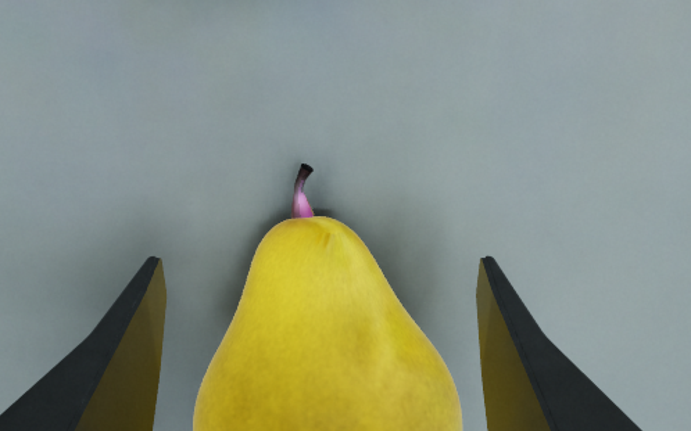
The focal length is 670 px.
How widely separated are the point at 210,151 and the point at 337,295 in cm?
6.0

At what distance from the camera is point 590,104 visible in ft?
0.643

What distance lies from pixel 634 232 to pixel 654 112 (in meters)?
0.040

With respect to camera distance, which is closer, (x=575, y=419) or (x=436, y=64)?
(x=575, y=419)

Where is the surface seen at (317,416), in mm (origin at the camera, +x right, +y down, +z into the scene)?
(-7, 49, 166)

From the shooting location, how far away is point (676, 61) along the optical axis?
0.190 metres

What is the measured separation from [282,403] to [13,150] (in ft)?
0.374

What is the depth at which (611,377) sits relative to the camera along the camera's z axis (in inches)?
9.55

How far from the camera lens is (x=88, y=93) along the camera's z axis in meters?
0.195

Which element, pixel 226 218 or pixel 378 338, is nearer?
pixel 378 338

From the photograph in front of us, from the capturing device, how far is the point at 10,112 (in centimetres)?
19.8

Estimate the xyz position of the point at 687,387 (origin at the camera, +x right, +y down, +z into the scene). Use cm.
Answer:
(12.2, 6.1, 24.4)

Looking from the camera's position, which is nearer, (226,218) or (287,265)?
(287,265)

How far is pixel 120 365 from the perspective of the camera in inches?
5.15

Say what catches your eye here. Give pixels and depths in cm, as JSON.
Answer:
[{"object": "yellow pear", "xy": [362, 403], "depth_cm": 16.9}]

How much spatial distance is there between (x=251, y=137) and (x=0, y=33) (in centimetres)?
7.6

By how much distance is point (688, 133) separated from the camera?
0.656 feet

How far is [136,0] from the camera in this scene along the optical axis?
0.600 feet
